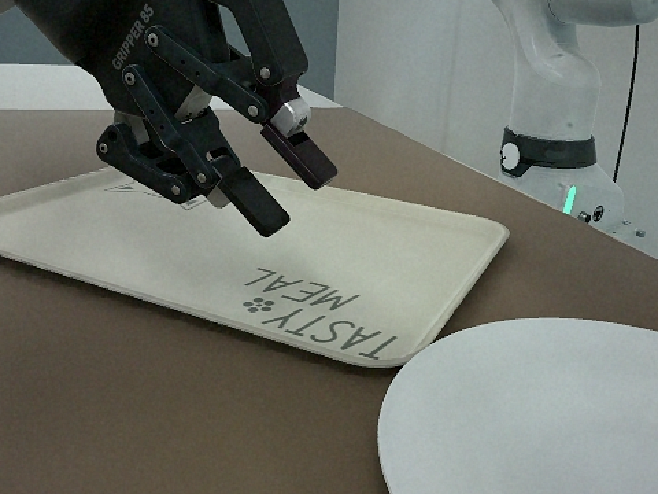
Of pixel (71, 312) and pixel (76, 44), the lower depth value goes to pixel (76, 44).
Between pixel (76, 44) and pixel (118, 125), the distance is 4.6 centimetres.
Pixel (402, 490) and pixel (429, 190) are 47.4 centimetres apart.
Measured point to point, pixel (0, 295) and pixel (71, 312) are 5.2 centimetres apart.
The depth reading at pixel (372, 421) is 30.9 centimetres.
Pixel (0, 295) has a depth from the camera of 41.2 centimetres.
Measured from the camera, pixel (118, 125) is 34.2 centimetres away.
